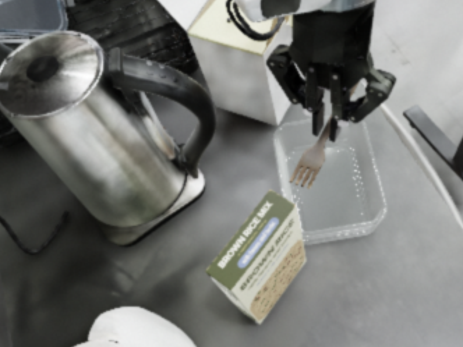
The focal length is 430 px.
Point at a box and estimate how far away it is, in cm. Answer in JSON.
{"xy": [255, 262], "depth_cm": 40.7}
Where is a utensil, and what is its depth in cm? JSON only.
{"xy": [310, 156], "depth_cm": 48.7}
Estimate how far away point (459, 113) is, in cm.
167.5
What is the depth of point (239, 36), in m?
0.548
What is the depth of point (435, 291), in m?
0.547
